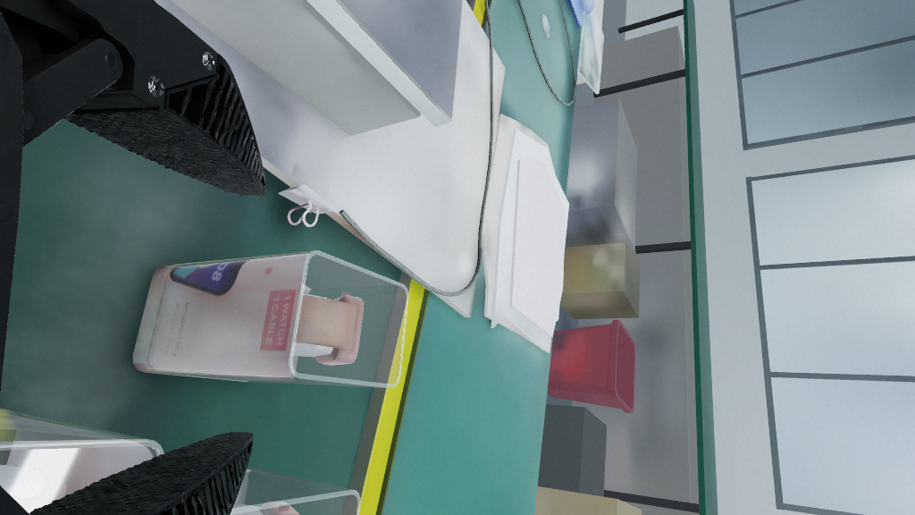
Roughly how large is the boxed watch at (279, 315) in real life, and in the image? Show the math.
Real size ≈ 15.7 cm
Edges: (143, 309), (406, 322)
Size in pixels = √((406 - 143)² + (322 - 309)²) = 263 px
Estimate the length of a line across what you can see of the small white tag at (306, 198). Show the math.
Real size ≈ 3.1 cm
Edges: (302, 185), (315, 223)
Size in pixels = √((315 - 302)² + (223 - 185)²) = 40 px
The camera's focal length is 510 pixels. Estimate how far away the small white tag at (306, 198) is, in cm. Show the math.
Distance from the camera = focal length × real size / size in pixels = 510 × 3.1 / 40 = 39.5 cm
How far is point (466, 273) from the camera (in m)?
0.60
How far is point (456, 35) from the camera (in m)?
0.42
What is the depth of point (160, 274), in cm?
30.8
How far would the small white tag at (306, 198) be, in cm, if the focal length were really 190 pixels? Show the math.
Distance from the camera = focal length × real size / size in pixels = 190 × 3.1 / 40 = 14.7 cm
